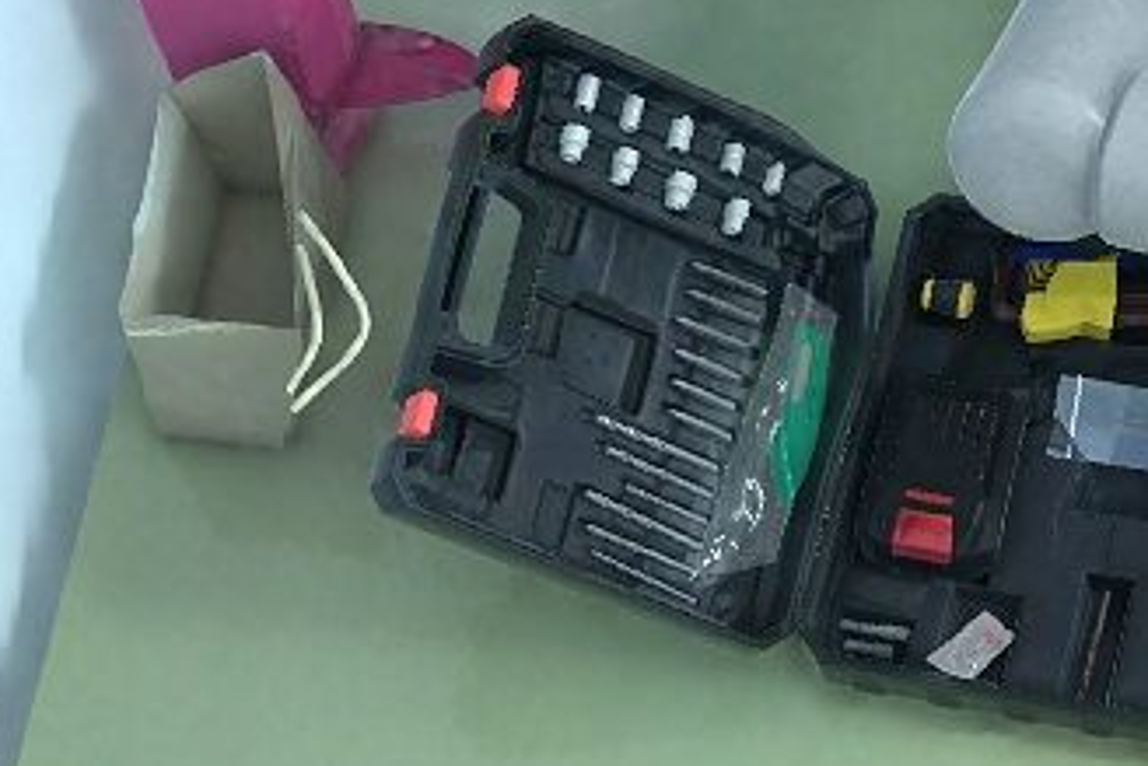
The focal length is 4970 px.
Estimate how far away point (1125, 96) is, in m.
2.222
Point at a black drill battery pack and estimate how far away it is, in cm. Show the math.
Pixel: (929, 501)
Opposite edges: (871, 464), (1011, 493)
Span in the image = √((1011 - 871)² + (493 - 464)²) = 143 px
True span ≈ 7.6 cm
Distance = focal length × true span / span in the image = 4970 × 7.6 / 143 = 264.1 cm
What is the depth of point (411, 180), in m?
2.867
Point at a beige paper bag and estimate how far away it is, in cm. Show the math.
Pixel: (194, 309)
Opposite edges: (208, 67), (263, 443)
Span in the image = √((263 - 208)² + (443 - 67)²) = 380 px
True span ≈ 21.7 cm
Distance = focal length × true span / span in the image = 4970 × 21.7 / 380 = 283.8 cm
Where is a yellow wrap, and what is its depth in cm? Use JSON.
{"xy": [1065, 285], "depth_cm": 271.0}
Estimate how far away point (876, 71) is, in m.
2.836
